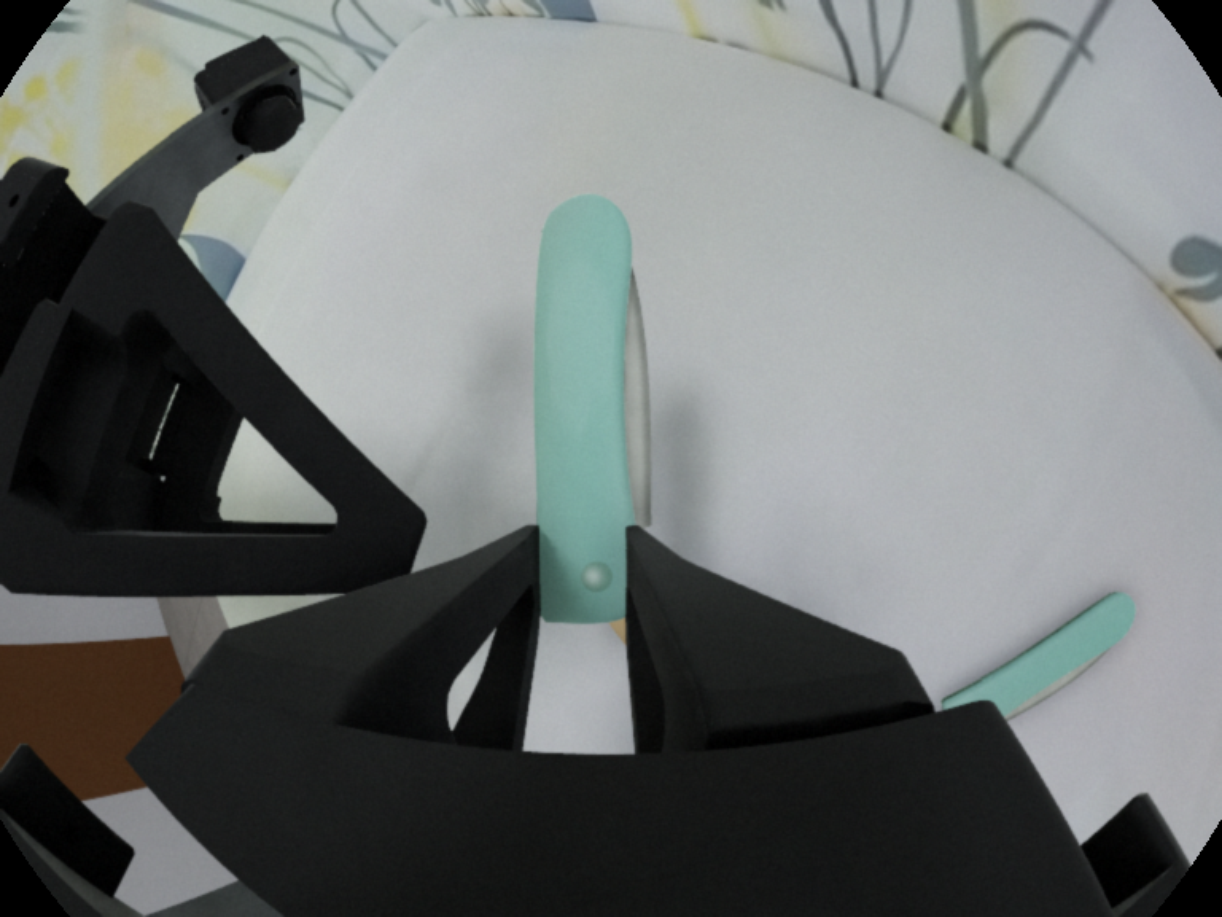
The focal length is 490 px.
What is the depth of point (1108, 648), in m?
0.115
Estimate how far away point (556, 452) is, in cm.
10.3
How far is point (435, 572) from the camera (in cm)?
6.2
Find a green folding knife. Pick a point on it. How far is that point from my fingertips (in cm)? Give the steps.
Where the fingertips would meet: pixel (583, 550), depth ≈ 10.8 cm
Green folding knife: pixel (586, 542), depth ≈ 10.2 cm
Ahead = object depth - fingertip depth = 10.2 - 10.8 = -0.6 cm
Right of the fingertips ≈ 0.1 cm
Down from the fingertips ≈ -0.3 cm
Total distance = sqrt(ahead^2 + right^2 + down^2) = sqrt((-0.6)^2 + 0.1^2 + (-0.3)^2) = 0.7 cm
